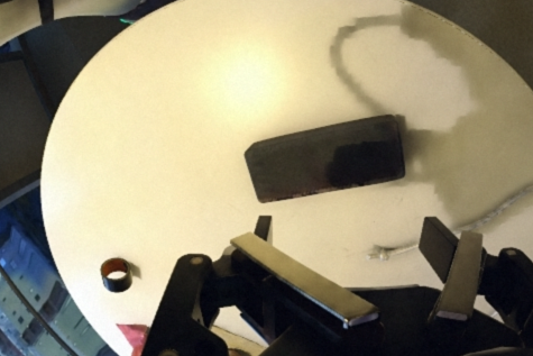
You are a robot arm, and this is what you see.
between the tape roll and the dark grey eraser block which is further from camera the tape roll
Need the dark grey eraser block's length. 12.4 centimeters
Quick check: width of the dark grey eraser block? 5.3 centimeters
What's the camera's distance to the white cord seen at 507,202? 23.1 centimeters
